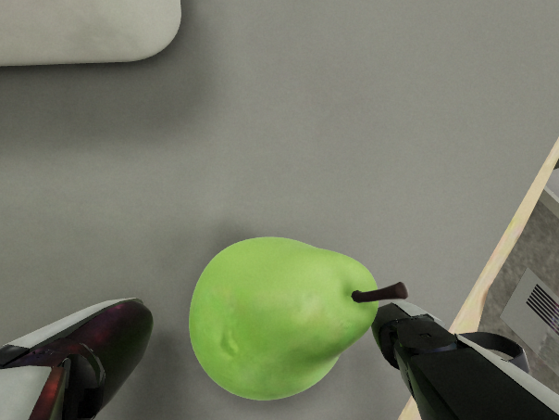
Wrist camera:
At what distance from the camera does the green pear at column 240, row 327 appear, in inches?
3.9
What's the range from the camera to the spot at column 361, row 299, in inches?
3.2
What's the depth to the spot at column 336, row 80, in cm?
20.5
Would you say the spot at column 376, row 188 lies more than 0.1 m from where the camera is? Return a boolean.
true
